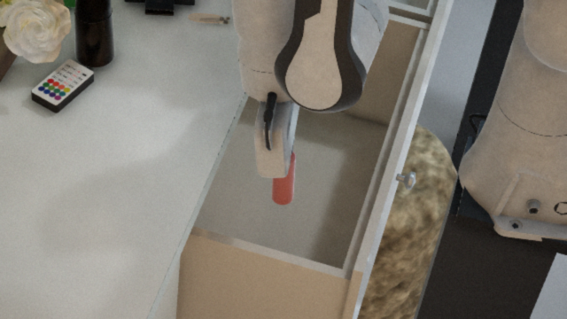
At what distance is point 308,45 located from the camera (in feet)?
4.466

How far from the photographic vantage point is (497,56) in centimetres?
255.5

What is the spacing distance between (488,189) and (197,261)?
0.381 metres

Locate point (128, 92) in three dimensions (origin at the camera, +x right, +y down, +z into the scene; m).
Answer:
(-0.201, -0.087, 1.663)

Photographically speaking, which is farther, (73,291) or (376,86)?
(376,86)

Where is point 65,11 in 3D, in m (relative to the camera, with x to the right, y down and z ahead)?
(-0.268, -0.181, 1.578)

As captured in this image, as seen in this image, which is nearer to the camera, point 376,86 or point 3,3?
point 3,3

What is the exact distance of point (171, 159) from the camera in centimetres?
159.2

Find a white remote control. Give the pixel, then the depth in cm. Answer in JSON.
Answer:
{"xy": [75, 81], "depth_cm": 164.5}

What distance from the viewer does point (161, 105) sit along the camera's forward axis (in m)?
1.653

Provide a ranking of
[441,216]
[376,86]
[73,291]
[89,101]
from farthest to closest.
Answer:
[441,216] > [376,86] > [89,101] > [73,291]

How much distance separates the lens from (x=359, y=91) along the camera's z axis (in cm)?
139.4

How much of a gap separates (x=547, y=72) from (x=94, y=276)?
21.92 inches

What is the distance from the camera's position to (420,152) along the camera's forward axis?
236.9cm

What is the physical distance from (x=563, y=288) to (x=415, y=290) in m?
0.378

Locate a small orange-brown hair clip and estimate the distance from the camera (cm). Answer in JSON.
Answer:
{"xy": [195, 16], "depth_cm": 176.8}

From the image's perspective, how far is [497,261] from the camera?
1.621 meters

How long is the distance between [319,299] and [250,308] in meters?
0.107

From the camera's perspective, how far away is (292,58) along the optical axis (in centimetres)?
137.7

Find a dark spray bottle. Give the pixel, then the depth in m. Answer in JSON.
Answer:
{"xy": [89, 40], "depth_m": 1.650}
